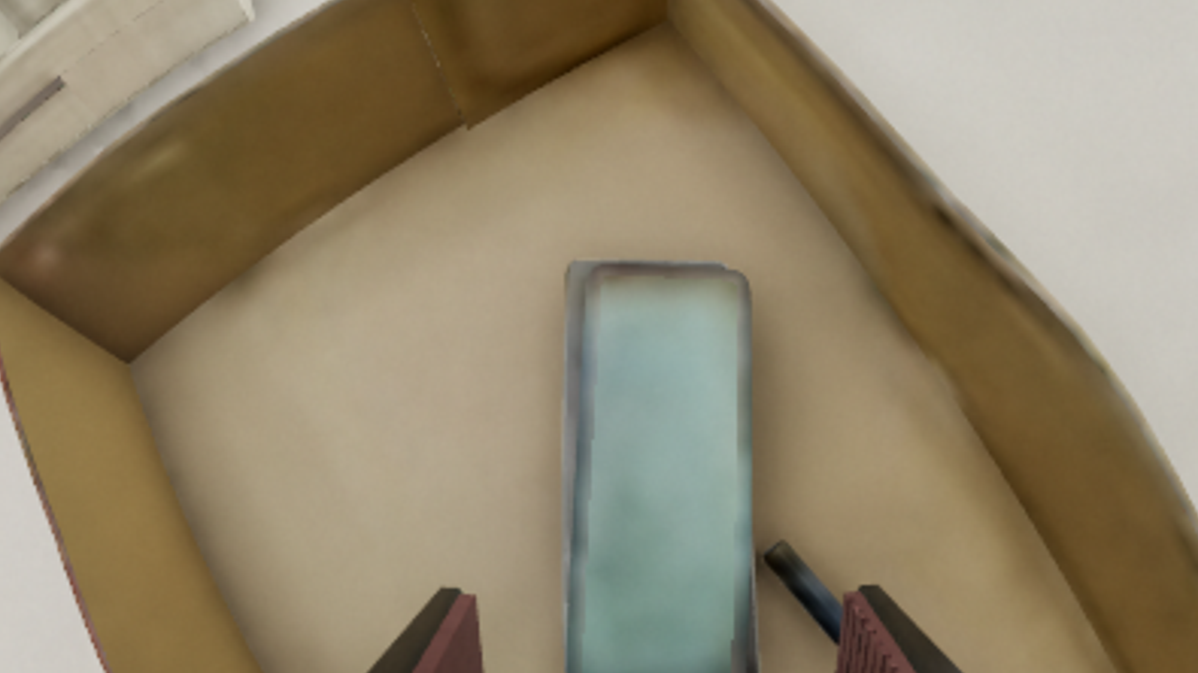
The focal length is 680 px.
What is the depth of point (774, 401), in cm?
18.8
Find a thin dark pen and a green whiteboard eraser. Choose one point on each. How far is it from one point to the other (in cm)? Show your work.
Thin dark pen: pixel (820, 601), depth ≈ 16.5 cm
Green whiteboard eraser: pixel (686, 538), depth ≈ 14.7 cm
Gap in the image plane ≈ 4.5 cm
Depth gap = 16.5 − 14.7 = 1.8 cm
Total distance = √(gap in the image plane² + depth gap²) = √(4.5² + 1.8²) = 4.8 cm
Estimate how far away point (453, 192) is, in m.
0.20
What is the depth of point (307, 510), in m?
0.18
